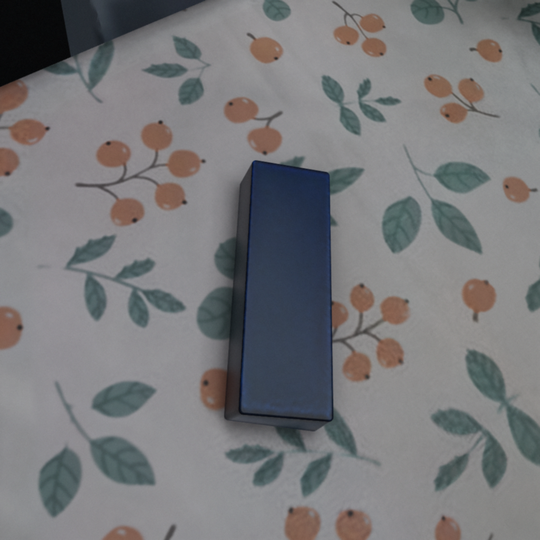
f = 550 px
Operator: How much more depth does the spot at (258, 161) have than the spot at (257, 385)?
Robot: From the viewpoint, the spot at (258, 161) is farther than the spot at (257, 385) by approximately 51 mm.
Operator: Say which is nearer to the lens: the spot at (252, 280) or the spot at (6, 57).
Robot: In this photo, of the spot at (252, 280) and the spot at (6, 57), the one closer to the camera is the spot at (252, 280).
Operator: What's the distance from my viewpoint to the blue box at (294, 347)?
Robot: The picture puts the blue box at (294, 347) at a depth of 304 mm.
